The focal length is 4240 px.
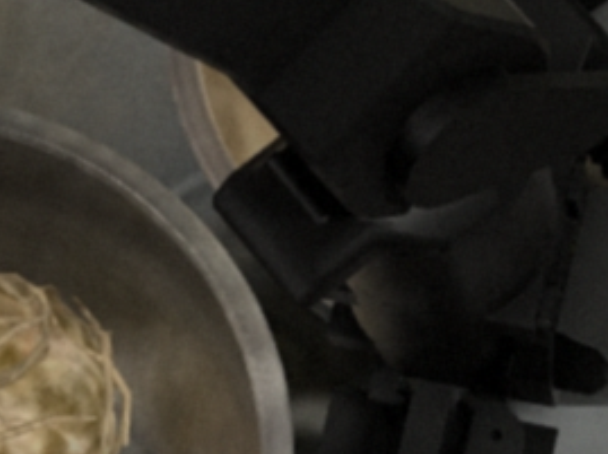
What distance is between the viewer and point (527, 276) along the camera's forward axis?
3.337 ft

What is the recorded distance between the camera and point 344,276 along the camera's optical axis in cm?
96.5

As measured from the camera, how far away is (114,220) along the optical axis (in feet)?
3.959

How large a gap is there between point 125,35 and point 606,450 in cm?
20.5

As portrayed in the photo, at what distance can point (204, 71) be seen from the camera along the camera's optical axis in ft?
4.046

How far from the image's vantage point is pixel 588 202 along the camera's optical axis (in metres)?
1.043

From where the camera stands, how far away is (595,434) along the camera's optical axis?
4.019 feet

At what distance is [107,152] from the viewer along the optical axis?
3.885 feet

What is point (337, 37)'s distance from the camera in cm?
88.1

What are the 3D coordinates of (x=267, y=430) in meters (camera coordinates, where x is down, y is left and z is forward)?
(0.054, 0.010, 1.137)

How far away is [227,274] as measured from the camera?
1.162 m

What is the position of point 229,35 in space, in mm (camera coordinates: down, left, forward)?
(-39, 15, 857)

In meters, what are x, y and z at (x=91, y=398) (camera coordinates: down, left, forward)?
(0.047, 0.059, 1.174)
